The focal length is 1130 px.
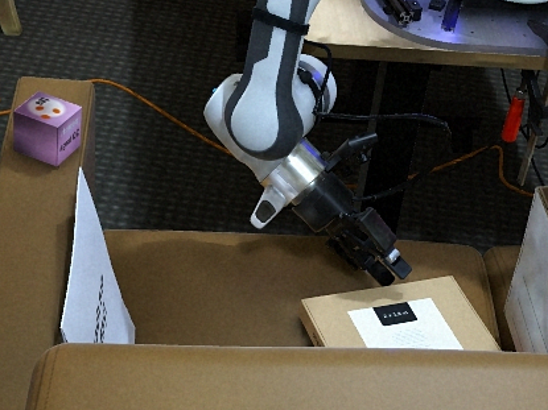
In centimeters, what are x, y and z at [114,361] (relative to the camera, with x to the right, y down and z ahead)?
(-12.8, 12.7, 92.3)

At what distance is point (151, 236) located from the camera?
5.428ft

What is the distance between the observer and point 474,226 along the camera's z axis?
247.8cm

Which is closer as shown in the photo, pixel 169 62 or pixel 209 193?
pixel 209 193

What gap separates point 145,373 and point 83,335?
1.002ft

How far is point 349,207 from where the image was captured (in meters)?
1.508

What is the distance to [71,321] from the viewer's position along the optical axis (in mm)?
1160

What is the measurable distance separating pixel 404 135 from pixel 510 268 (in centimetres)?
26.4

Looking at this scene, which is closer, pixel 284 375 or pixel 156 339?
pixel 284 375

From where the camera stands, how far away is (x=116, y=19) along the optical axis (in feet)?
9.894

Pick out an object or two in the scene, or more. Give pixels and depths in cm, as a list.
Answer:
- white wedge [94, 298]: 127.6 cm

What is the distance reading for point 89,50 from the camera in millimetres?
2882

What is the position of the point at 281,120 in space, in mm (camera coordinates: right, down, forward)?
(10, -102, 1373)

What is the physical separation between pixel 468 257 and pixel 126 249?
510 mm

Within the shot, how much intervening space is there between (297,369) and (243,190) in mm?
1577

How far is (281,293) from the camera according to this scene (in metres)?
1.557

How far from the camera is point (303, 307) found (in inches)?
58.52

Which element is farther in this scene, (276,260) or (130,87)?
(130,87)
